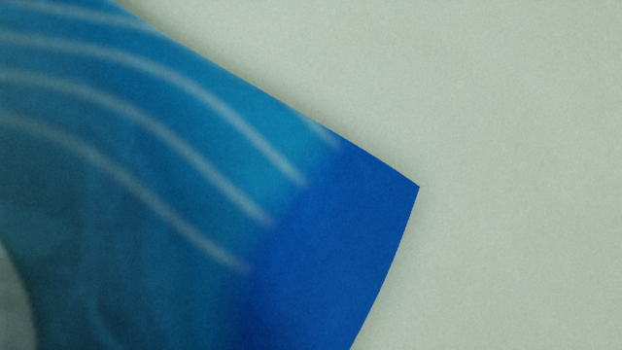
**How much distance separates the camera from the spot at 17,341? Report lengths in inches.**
Approx. 2.8 in.

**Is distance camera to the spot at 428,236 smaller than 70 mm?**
No.

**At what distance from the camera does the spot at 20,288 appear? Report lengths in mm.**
Approx. 72 mm.

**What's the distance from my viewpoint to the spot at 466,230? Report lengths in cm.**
Approx. 10.7 cm.

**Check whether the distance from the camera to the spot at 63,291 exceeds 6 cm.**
Yes.

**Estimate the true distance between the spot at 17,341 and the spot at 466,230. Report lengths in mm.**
Approx. 65 mm.

